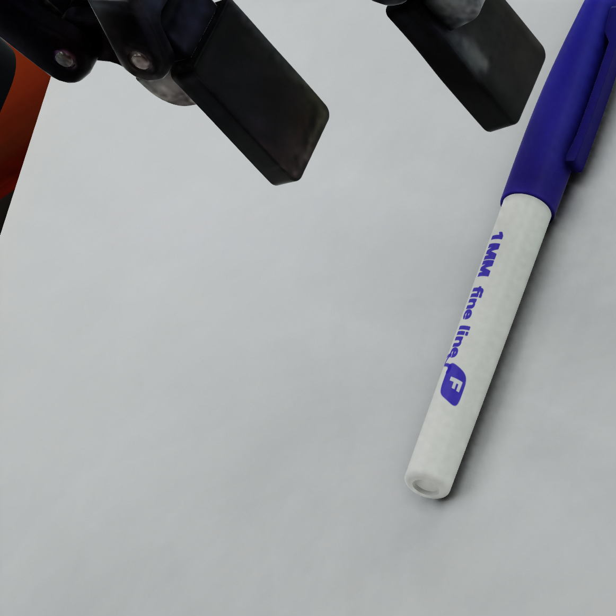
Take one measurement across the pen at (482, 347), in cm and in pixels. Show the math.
Physical size: about 1.0 cm
Opposite edges: (454, 337), (500, 354)
Apparent size = sqrt((500 - 454)^2 + (354 - 337)^2) = 49 px
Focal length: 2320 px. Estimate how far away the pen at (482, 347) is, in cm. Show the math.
Distance from the camera = focal length * physical size / apparent size = 2320 * 1.0 / 49 = 47.3 cm
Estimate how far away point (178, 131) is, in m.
0.663
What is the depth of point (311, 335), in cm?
55.1
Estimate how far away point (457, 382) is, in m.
0.484
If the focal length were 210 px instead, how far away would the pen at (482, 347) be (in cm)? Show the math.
Distance from the camera = focal length * physical size / apparent size = 210 * 1.0 / 49 = 4.3 cm
